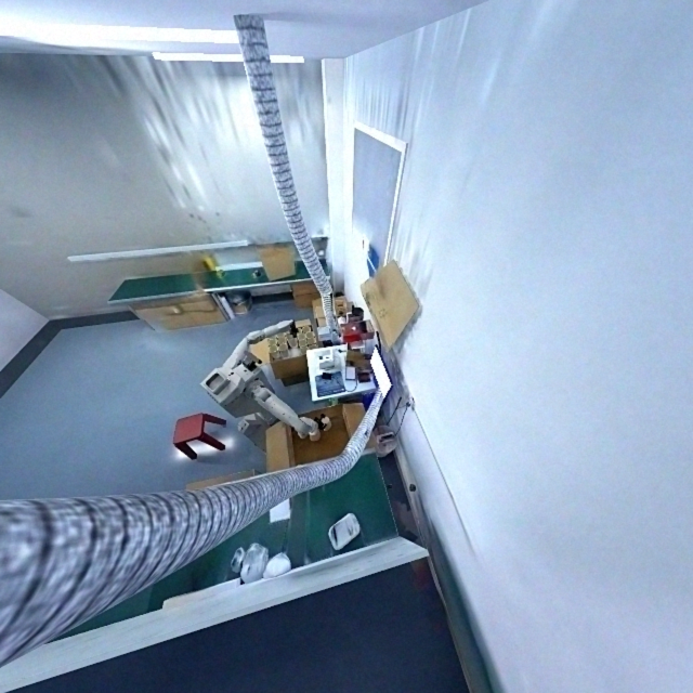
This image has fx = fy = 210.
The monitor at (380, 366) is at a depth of 1.8 m.
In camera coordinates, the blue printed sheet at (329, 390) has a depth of 2.1 m.
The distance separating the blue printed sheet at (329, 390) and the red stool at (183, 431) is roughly 1.6 m.
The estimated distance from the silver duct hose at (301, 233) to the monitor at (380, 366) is 1.2 m.
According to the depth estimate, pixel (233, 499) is 0.5 m from the camera.
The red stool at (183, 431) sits 2.2 m from the camera.
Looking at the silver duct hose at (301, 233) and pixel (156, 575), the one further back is the silver duct hose at (301, 233).
